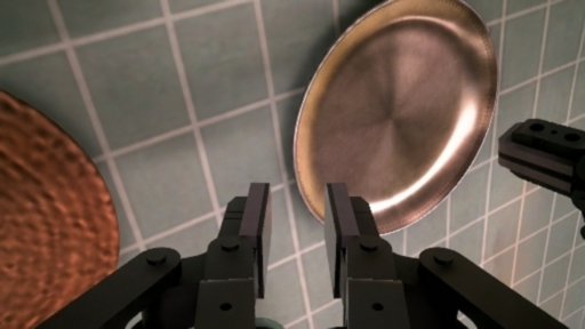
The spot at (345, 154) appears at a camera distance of 27 centimetres.
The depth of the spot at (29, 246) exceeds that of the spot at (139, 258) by 7 centimetres.
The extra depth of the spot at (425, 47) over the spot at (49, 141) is 8 centimetres.
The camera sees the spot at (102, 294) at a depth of 11 centimetres.
